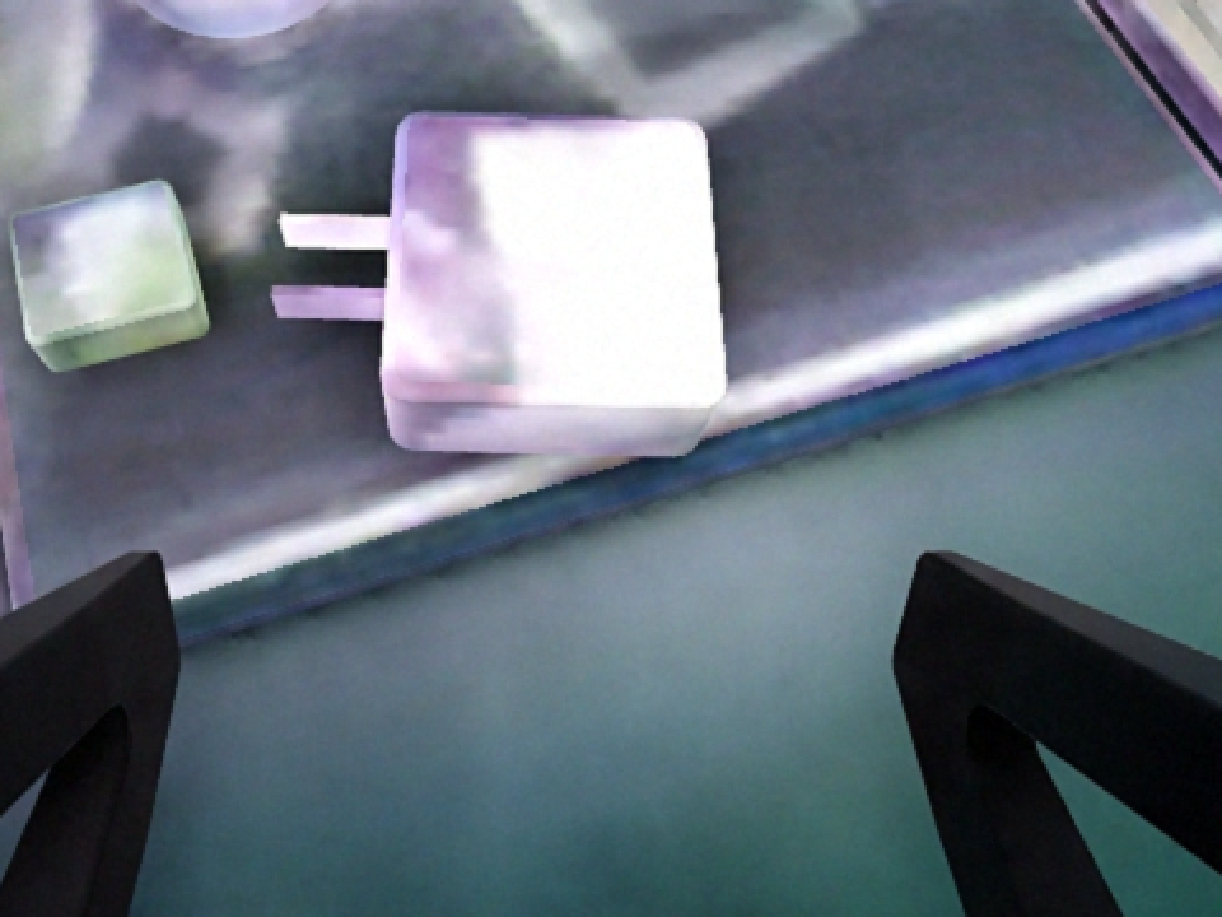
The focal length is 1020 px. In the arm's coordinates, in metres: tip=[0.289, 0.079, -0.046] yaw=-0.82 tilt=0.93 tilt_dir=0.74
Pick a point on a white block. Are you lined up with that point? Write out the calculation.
White block: at (510, 281)
Where the gripper would land, going straight down: (514, 691)
Offset right in the image ≈ -0.001 m
Offset up in the image ≈ 0.050 m
Image right, in the arm's axes = (cos(yaw), sin(yaw)) = (cos(-0.82), sin(-0.82)) = (0.682, -0.731)
Image up, in the arm's axes = (-sin(yaw), cos(yaw)) = (0.731, 0.682)
Move = offset right * image right + offset up * image up = -0.001 * (0.682, -0.731) + 0.050 * (0.731, 0.682) = (0.036, 0.035) m
Target = tip + move = (0.289, 0.079) + (0.036, 0.035) = (0.325, 0.114) m
Length of the move = sqrt(0.036^2 + 0.035^2) = 0.050 m
Lined up (within 0.02 m)? 0.050 >= 0.02, so no
